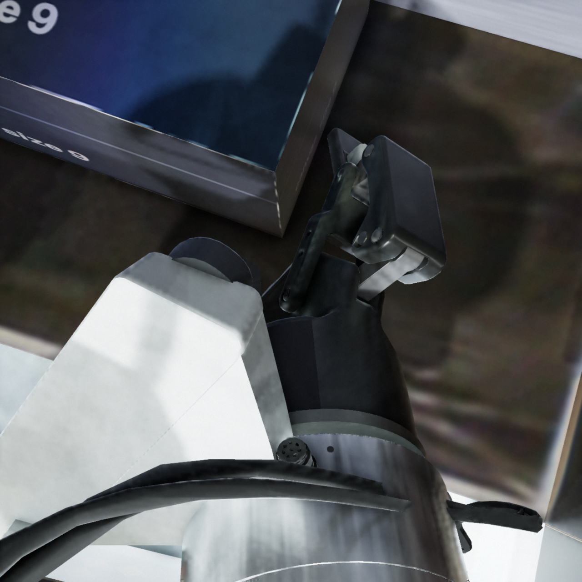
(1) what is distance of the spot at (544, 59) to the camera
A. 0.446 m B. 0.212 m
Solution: A
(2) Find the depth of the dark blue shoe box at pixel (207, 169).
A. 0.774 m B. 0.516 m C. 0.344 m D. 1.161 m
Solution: C
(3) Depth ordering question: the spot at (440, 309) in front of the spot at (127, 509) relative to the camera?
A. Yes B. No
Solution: B
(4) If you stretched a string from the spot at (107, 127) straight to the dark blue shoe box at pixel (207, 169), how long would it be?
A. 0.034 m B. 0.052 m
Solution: B
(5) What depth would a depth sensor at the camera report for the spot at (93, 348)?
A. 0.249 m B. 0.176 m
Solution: B
